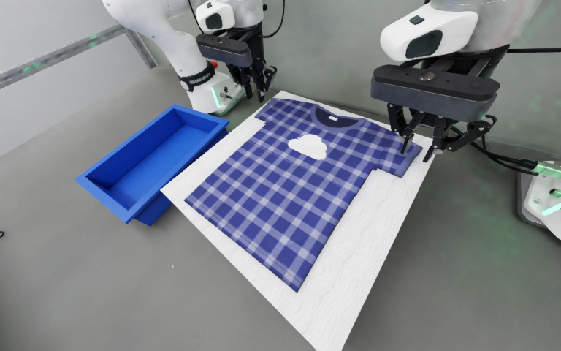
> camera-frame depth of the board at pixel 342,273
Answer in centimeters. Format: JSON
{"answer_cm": 29}
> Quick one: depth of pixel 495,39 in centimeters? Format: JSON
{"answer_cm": 18}
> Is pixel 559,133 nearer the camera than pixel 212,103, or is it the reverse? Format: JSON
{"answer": "pixel 559,133"}
